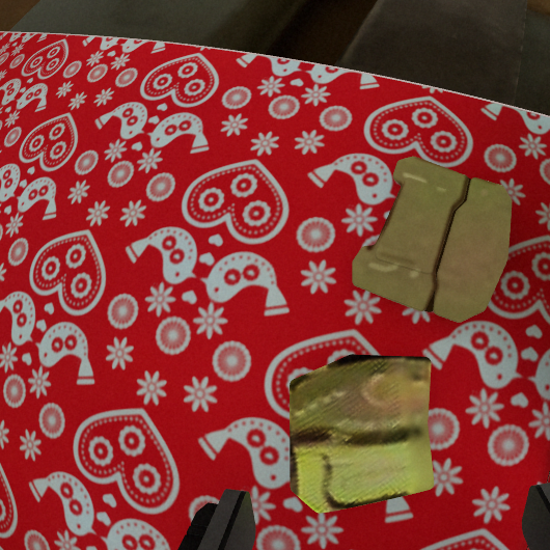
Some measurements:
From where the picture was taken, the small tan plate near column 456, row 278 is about 19 centimeters away.
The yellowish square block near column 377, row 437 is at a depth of 17 centimeters.
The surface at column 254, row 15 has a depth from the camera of 35 centimeters.
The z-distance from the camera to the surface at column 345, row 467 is 17 centimeters.
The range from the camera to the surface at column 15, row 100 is 33 centimeters.
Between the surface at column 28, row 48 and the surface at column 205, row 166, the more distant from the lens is the surface at column 28, row 48.
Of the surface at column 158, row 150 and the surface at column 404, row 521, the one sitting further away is the surface at column 158, row 150.
